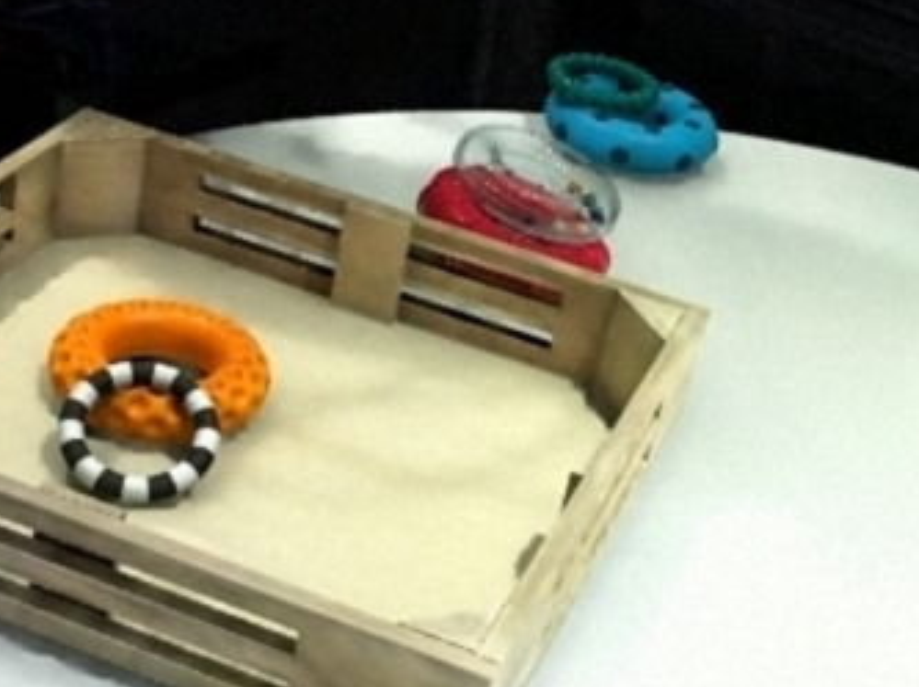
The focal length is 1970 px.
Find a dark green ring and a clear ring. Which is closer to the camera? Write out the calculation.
Dark green ring: pixel (605, 67), depth ≈ 110.6 cm
Clear ring: pixel (528, 208), depth ≈ 89.0 cm
Depths: 89.0 < 110.6
Closer: clear ring
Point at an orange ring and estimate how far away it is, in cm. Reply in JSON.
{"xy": [106, 332], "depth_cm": 79.3}
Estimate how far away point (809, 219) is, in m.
1.056
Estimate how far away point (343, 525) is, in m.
0.737
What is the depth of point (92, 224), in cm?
89.8
